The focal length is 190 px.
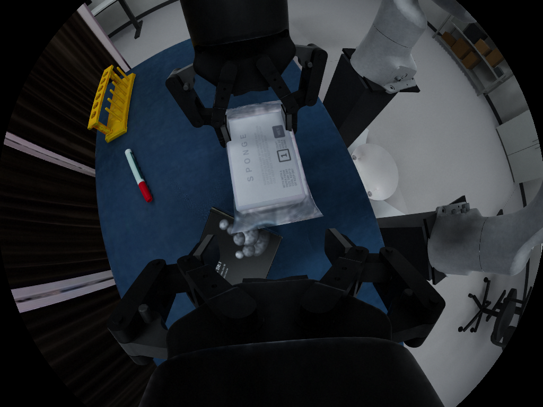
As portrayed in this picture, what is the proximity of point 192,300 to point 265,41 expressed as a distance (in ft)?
0.595

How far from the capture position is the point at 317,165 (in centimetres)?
34.6

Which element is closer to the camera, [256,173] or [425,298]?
[425,298]

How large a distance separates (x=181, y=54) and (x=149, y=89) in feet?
0.478

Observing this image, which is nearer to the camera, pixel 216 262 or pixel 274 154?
pixel 216 262

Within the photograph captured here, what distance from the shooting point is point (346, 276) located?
71 millimetres

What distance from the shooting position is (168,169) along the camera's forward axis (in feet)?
1.138

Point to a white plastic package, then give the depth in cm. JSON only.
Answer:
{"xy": [253, 150], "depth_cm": 18.6}

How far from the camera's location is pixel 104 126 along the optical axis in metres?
0.315

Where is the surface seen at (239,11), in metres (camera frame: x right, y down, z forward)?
(-0.018, -0.109, 0.067)

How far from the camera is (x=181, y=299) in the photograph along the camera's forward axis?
1.031 feet

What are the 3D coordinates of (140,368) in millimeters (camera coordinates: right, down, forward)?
(-537, 676, 424)

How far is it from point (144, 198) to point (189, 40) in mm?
512

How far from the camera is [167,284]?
0.299ft

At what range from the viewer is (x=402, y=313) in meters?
0.056

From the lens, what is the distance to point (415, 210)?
105.3 centimetres

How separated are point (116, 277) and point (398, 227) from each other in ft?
2.372

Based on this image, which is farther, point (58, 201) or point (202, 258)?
point (58, 201)

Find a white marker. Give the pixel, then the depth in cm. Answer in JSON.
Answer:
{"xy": [138, 176], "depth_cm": 32.9}

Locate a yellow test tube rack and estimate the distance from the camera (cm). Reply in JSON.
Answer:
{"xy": [123, 91], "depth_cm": 34.5}
